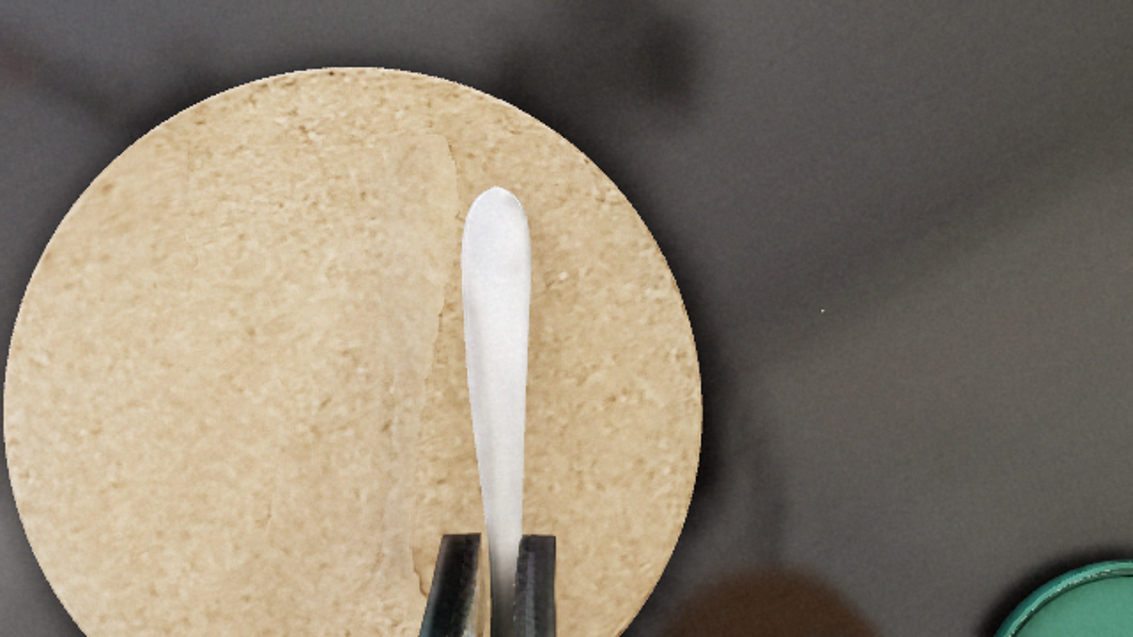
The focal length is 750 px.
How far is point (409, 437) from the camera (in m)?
0.197
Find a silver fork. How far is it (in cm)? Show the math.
Position in the image: (501, 361)
Edge pixels: (470, 412), (525, 412)
Apparent span = 525 − 470 = 55 px
Actual span ≈ 1.1 cm
Depth = focal length × actual span ÷ apparent span = 750 × 1.1 ÷ 55 = 15.0 cm
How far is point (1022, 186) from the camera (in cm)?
20.9
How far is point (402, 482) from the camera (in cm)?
19.7
